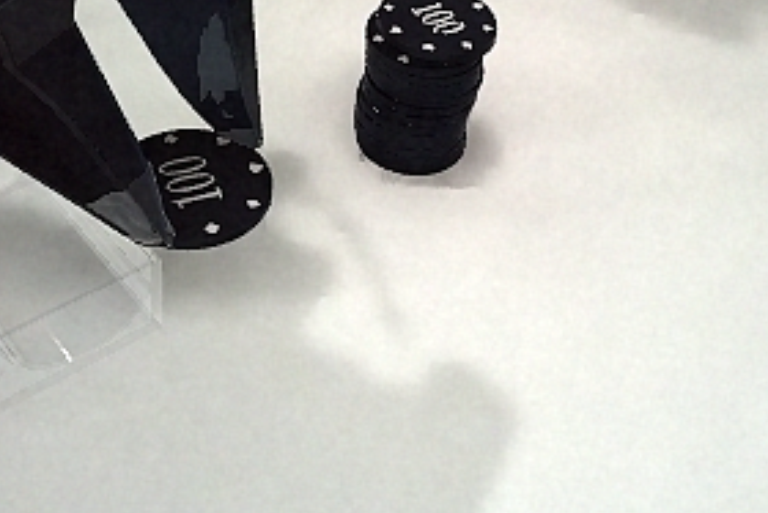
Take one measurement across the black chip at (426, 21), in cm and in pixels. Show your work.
Real size ≈ 3.8 cm
Edge pixels: (379, 21), (495, 21)
Size in the image = 495 − 379 = 116 px
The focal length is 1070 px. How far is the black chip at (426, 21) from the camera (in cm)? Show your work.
Depth = focal length × real size / size in the image = 1070 × 3.8 / 116 = 35.1 cm
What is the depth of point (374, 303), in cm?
31.7
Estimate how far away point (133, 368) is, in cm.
28.8
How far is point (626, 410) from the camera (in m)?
0.301
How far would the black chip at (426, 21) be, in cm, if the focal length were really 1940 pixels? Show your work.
Depth = focal length × real size / size in the image = 1940 × 3.8 / 116 = 63.6 cm
